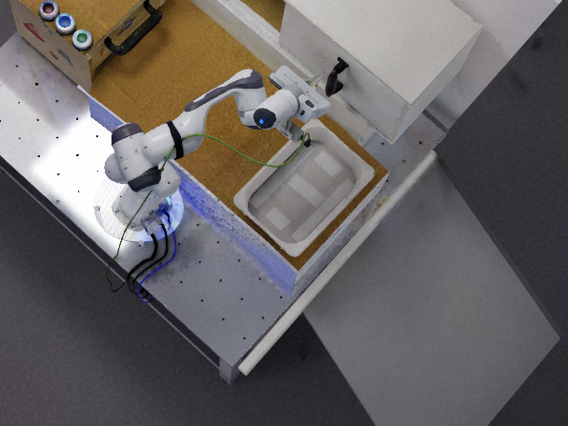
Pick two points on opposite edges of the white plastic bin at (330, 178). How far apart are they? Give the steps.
True span ~ 41.2 cm
Edge pixels: (263, 230), (344, 144)
Span in the image = sqrt((344 - 263)**2 + (230 - 144)**2) = 118 px
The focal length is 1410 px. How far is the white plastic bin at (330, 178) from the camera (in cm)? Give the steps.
Distance = focal length * true span / span in the image = 1410 * 41.2 / 118 = 492.3 cm
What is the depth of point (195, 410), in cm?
553.2
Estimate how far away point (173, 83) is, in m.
4.906
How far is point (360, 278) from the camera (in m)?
4.913
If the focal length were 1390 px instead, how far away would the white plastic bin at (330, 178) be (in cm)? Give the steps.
Distance = focal length * true span / span in the image = 1390 * 41.2 / 118 = 485.3 cm
